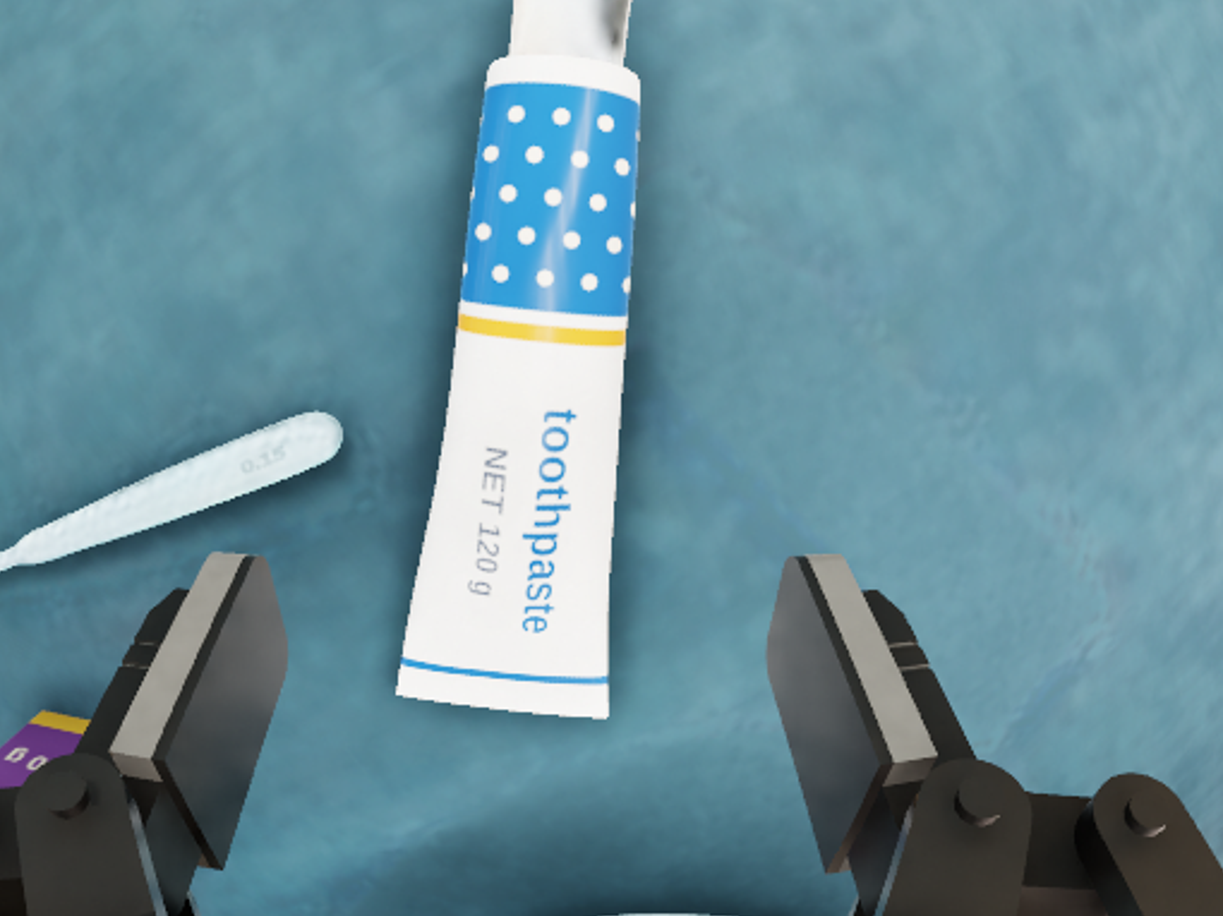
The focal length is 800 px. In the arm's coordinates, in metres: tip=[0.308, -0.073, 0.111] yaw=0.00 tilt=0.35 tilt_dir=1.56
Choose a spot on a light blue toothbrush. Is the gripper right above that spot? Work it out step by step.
Light blue toothbrush: pixel (94, 523)
Where the gripper would land: (528, 478)
Gap right in the image: about -0.126 m
Gap up in the image: about -0.021 m
Image right, in the arm's axes = (cos(yaw), sin(yaw)) = (cos(0.00), sin(0.00)) = (1.000, 0.000)
Image up, in the arm's axes = (-sin(yaw), cos(yaw)) = (0.000, 1.000)
Move = gap right * image right + gap up * image up = -0.126 * (1.000, 0.000) + (-0.021) * (0.000, 1.000) = (-0.126, -0.021) m
Goal = tip + move = (0.308, -0.073) + (-0.126, -0.021) = (0.182, -0.094) m
Length of the move = sqrt((-0.126)^2 + (-0.021)^2) = 0.128 m
Lined up (within 0.02 m)? 0.128 >= 0.02, so no
